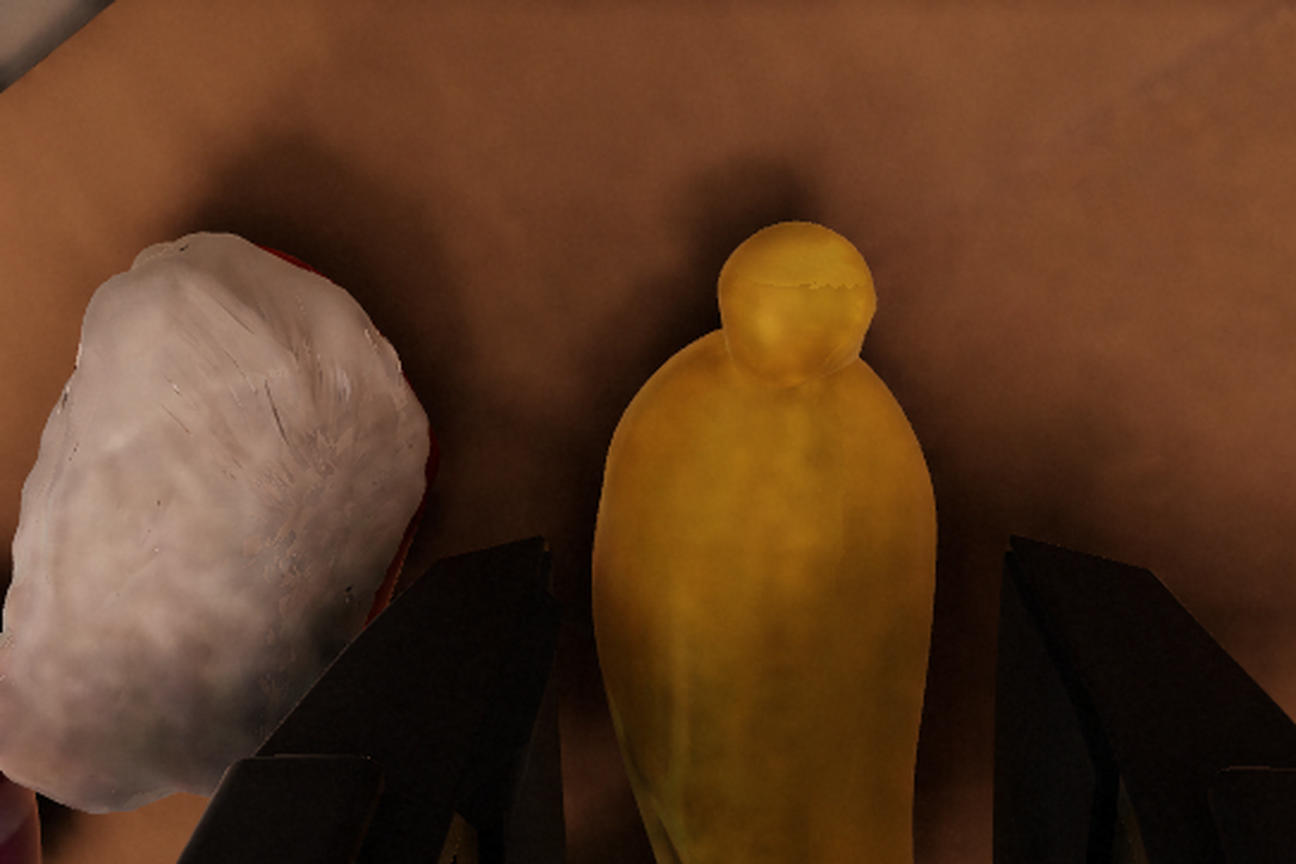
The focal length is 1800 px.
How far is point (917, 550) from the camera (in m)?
0.131
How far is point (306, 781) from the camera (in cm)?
9.9
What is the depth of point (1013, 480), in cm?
14.6
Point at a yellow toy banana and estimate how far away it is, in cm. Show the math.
Pixel: (819, 581)
Edge pixels: (591, 588), (935, 588)
Size in pixels = 935 − 591 = 344 px
True size ≈ 2.5 cm
Distance from the camera = focal length × true size / size in pixels = 1800 × 2.5 / 344 = 13.1 cm
